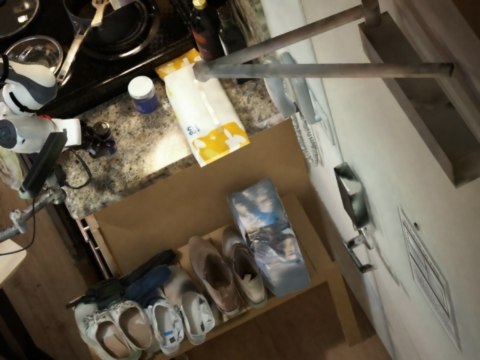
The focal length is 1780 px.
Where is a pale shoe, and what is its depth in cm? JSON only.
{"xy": [135, 327], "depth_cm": 471.5}
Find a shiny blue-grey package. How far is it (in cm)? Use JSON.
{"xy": [275, 251], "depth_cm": 460.0}
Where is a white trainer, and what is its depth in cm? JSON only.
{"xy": [154, 304], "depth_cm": 468.8}
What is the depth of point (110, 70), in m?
4.636
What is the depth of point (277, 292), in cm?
467.5
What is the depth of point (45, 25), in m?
4.760
